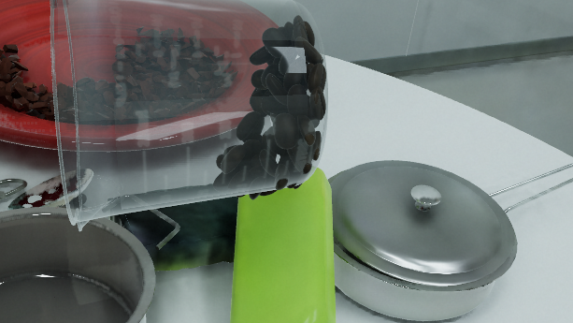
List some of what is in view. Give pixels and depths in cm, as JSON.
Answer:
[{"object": "green bottle", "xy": [278, 283], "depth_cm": 30.3}, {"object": "steel pot", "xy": [61, 307], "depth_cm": 32.2}, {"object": "clear container", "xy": [239, 107], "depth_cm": 22.4}]

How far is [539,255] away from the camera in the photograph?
0.396 m

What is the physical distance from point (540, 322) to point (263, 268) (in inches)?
5.56

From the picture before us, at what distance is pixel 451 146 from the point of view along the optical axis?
0.482m

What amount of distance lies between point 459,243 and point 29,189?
22.4cm

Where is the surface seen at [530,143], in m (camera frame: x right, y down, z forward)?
(0.163, -0.012, 0.497)

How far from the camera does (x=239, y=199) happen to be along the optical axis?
344 mm

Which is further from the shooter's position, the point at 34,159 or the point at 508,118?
the point at 508,118

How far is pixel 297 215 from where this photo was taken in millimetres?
323

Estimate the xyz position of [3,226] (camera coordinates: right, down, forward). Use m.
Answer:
(-0.122, 0.028, 0.315)

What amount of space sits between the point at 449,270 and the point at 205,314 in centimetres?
11.2

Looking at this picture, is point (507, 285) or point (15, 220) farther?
point (507, 285)

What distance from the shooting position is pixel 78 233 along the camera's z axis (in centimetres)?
32.5

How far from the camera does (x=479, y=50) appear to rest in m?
1.031

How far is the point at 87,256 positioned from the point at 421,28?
2.360 feet

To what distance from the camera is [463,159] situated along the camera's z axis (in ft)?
1.542

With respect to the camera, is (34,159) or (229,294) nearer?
(229,294)

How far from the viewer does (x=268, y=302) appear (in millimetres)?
298
